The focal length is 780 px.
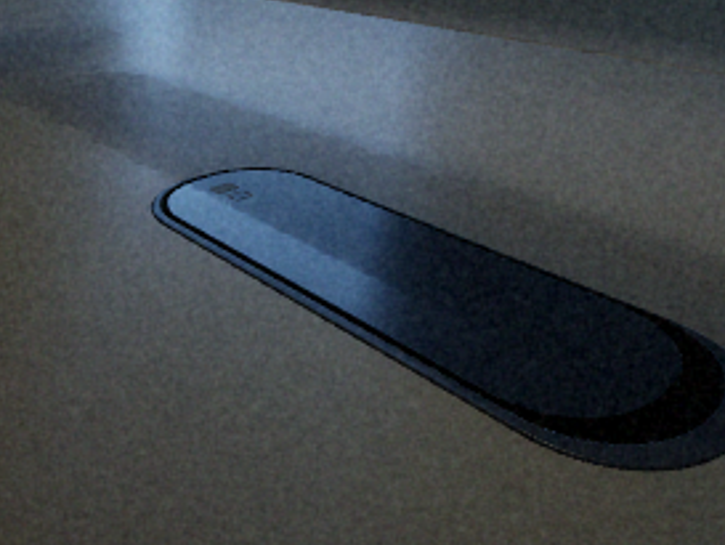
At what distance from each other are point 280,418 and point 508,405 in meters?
0.051

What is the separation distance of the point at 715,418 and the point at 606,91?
284 mm

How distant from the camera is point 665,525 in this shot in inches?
5.74

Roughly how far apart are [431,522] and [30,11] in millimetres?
678

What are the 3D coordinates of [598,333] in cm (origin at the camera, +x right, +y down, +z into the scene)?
(6.0, 1.5, 20.2)

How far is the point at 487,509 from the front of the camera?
149 millimetres

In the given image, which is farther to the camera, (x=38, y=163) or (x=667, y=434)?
(x=38, y=163)

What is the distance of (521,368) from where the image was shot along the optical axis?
18.8 cm

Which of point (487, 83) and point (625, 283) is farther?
point (487, 83)

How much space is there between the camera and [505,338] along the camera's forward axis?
0.655 feet

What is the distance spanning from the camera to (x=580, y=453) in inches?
6.36

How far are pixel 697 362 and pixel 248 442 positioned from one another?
11.4 cm

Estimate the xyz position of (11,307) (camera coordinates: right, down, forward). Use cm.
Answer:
(-9.8, 1.0, 21.8)

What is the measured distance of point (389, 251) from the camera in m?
0.245

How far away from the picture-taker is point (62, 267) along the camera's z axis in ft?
0.784

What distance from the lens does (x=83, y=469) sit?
15.9 cm

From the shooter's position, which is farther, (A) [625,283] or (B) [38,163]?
(B) [38,163]
